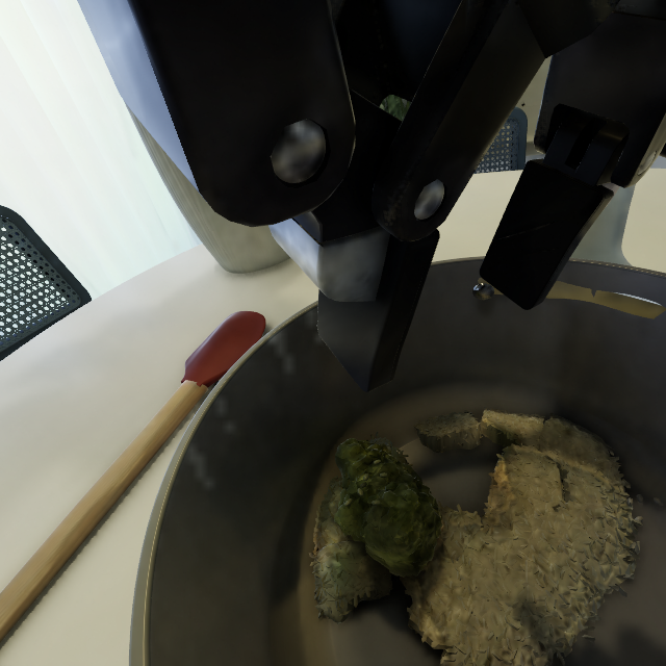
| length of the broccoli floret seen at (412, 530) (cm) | 5.8 |
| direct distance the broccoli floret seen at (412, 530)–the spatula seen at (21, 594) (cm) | 20.8 |
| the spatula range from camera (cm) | 18.0 |
